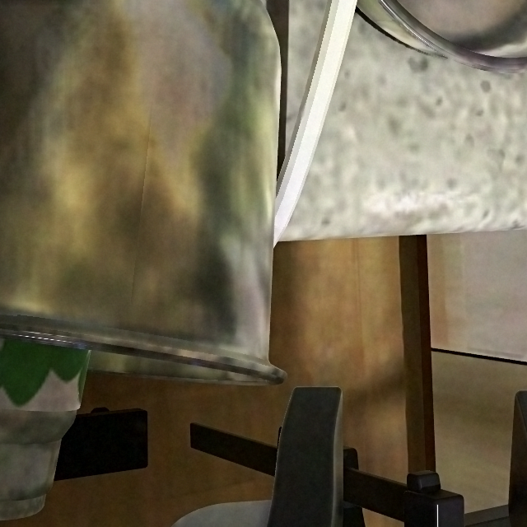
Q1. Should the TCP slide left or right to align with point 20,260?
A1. left

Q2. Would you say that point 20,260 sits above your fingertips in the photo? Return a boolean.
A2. true

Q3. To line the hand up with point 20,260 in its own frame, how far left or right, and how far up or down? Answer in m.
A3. left 0.059 m, up 0.028 m

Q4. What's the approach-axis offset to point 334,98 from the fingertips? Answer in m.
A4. 0.157 m

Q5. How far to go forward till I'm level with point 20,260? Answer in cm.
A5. 0.7 cm

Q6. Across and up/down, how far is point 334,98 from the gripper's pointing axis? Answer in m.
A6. left 0.021 m, up 0.028 m

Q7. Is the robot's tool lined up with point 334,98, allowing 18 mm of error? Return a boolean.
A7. false

